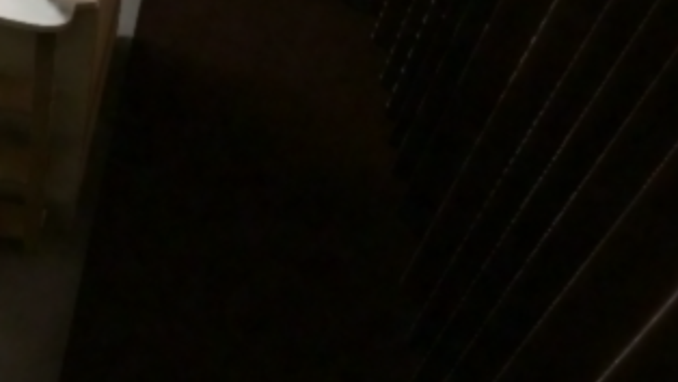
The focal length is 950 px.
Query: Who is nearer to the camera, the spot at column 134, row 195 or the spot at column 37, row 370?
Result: Pretty sure it's the spot at column 37, row 370.
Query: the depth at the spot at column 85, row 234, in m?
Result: It's 1.88 m away.
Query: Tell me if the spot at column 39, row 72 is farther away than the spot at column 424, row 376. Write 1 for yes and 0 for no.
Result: 0
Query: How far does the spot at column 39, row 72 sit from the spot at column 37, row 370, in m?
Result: The distance is about 0.53 m.
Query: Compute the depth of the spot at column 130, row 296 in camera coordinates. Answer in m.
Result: Somewhere near 1.80 m.
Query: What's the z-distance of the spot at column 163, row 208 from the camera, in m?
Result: About 1.98 m from the camera.
